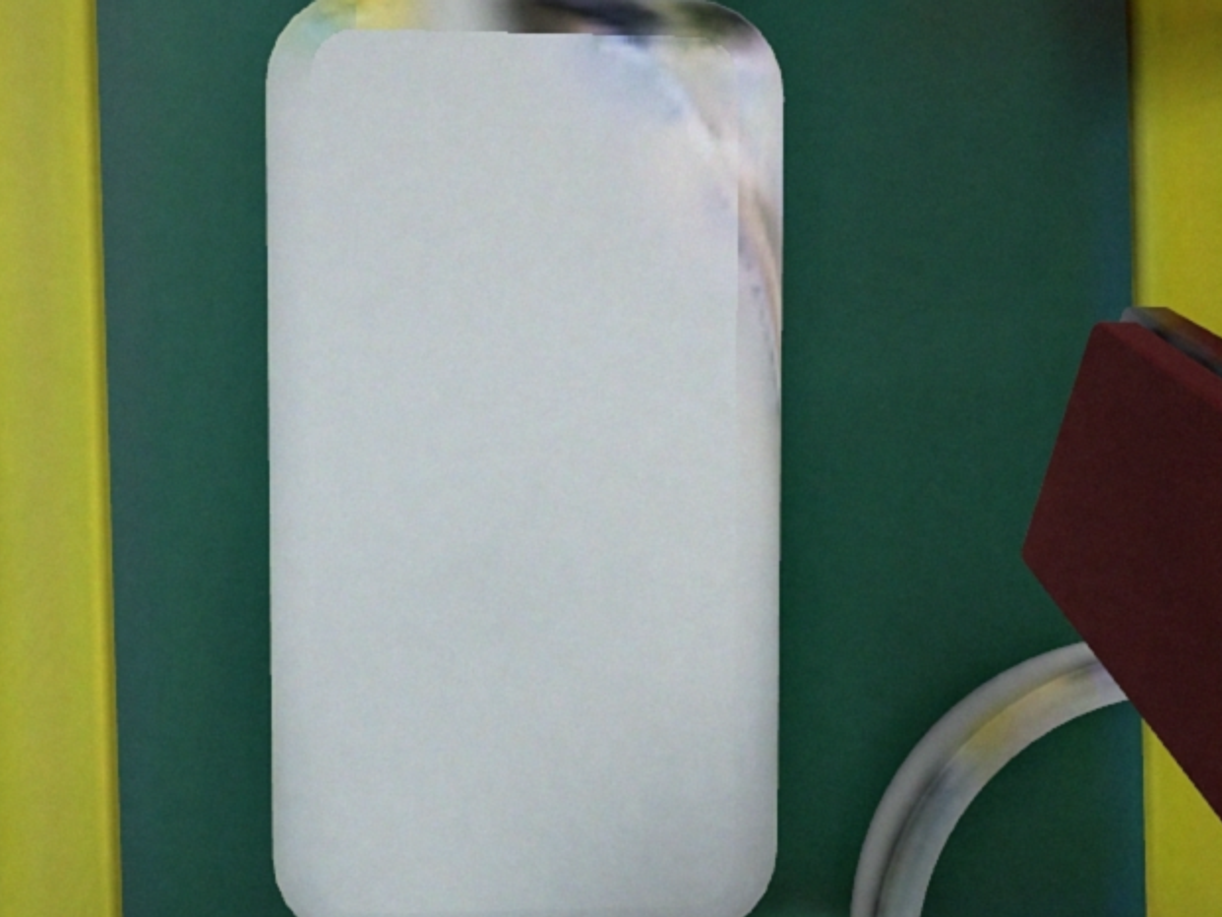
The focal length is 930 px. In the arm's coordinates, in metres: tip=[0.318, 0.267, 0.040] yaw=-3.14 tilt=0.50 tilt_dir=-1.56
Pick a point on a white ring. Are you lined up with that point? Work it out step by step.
White ring: pixel (900, 847)
Where the gripper would land: (526, 443)
Gap right in the picture ~ 0.054 m
Gap up in the picture ~ -0.058 m
Picture right, in the arm's axes = (cos(yaw), sin(yaw)) = (cos(-3.14), sin(-3.14)) = (-1.000, -0.002)
Picture up, in the arm's axes = (-sin(yaw), cos(yaw)) = (0.002, -1.000)
Move = gap right * picture right + gap up * picture up = 0.054 * (-1.000, -0.002) + (-0.058) * (0.002, -1.000) = (-0.054, 0.058) m
New position = tip + move = (0.318, 0.267) + (-0.054, 0.058) = (0.264, 0.325) m
Length of the move = sqrt((-0.054)**2 + 0.058**2) = 0.079 m
Lined up (within 0.02 m)? 0.079 >= 0.02, so no
